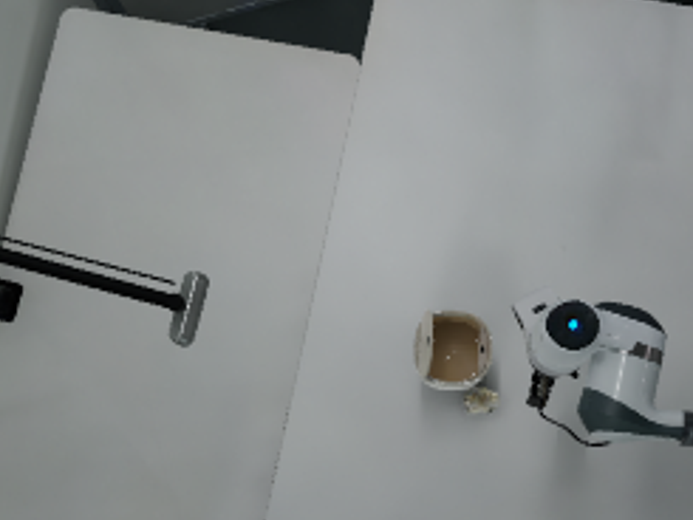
Report the depth value at the cream bin seen at <451, 357>.
Answer:
about 2.41 meters
Quick one: depth of pixel <151, 323>?
Answer:
about 2.45 meters
Let me know the depth of pixel <137, 315>.
Answer:
about 2.46 meters
I'd like the distance from the camera to pixel <239, 473>.
Answer:
about 2.40 meters
From this vantage point, how far off is pixel <666, 216>?
Answer:
about 2.43 meters
Is it more than 4 meters from the camera to pixel <329, 450>? (yes/no)
Answer:
no
Find the distance between pixel <329, 450> and the cream bin seen at <451, 357>.
Answer:
about 0.28 meters
